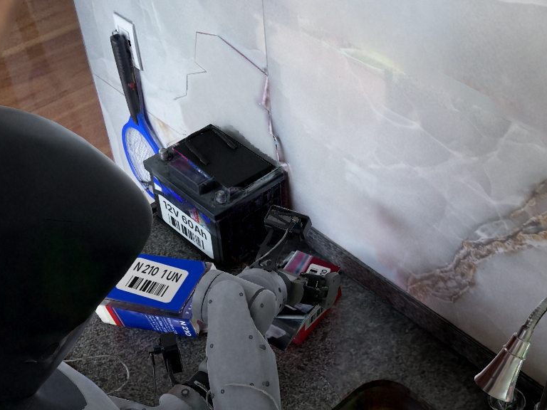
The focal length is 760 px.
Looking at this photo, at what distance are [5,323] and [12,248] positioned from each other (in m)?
0.06

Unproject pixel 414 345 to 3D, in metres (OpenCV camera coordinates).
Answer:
(0.246, 0.245, 1.323)

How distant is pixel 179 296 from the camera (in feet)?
4.47

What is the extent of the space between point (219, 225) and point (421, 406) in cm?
47.5

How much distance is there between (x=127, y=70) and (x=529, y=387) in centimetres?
108.1

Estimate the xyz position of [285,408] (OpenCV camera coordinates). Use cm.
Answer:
(2.0, 33.0, 124.1)

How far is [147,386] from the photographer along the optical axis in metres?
1.29

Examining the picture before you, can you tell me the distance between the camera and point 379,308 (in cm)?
139.1

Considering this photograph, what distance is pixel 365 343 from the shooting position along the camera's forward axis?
133.2cm

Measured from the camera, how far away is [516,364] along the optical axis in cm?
92.1

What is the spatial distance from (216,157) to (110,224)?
90.1cm

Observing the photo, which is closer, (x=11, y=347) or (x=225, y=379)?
(x=11, y=347)

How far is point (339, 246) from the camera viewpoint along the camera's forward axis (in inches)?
57.05

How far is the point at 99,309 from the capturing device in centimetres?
136.6

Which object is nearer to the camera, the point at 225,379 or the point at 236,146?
the point at 225,379

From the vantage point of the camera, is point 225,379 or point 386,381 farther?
point 386,381

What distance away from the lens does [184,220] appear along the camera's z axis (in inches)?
59.32
